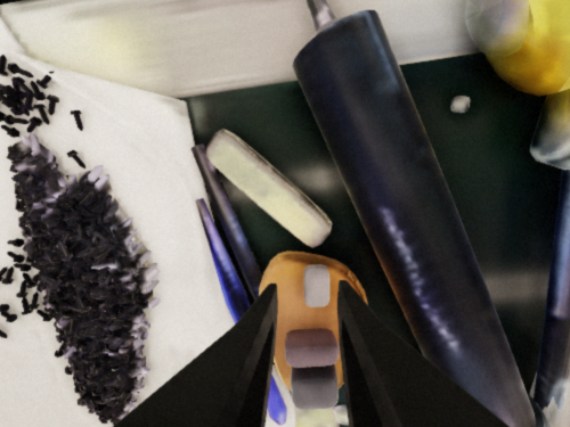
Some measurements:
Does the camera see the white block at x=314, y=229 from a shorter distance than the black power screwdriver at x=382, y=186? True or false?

false

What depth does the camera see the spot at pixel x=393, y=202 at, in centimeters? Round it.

Approximately 10 centimeters.

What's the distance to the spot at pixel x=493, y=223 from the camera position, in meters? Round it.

It's 0.14 meters away.

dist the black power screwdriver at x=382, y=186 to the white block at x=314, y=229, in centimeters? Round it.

4 centimeters or so.

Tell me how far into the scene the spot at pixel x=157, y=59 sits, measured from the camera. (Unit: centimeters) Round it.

It's 14 centimeters away.

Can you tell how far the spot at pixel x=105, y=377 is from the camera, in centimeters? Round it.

16 centimeters from the camera.

